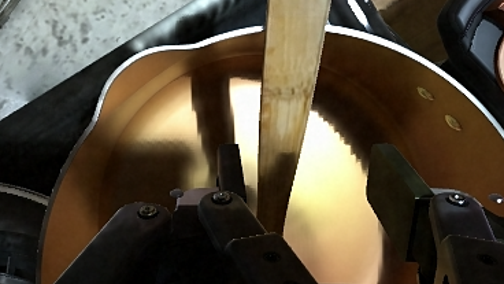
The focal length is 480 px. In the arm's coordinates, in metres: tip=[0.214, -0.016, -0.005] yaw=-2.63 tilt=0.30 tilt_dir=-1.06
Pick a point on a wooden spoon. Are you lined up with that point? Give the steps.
Wooden spoon: pixel (285, 43)
Going straight down, the gripper lands at: (276, 145)
Gap right in the picture ≈ -0.001 m
Gap up in the picture ≈ 0.047 m
Picture right, in the arm's axes = (cos(yaw), sin(yaw)) = (cos(-2.63), sin(-2.63)) = (-0.872, -0.490)
Picture up, in the arm's axes = (-sin(yaw), cos(yaw)) = (0.490, -0.872)
Move = gap right * picture right + gap up * picture up = -0.001 * (-0.872, -0.490) + 0.047 * (0.490, -0.872) = (0.024, -0.040) m
Goal = tip + move = (0.214, -0.016) + (0.024, -0.040) = (0.238, -0.056) m
Distance to move = sqrt(0.024^2 + (-0.040)^2) = 0.047 m
Lined up (within 0.02 m)? 0.047 >= 0.02, so no
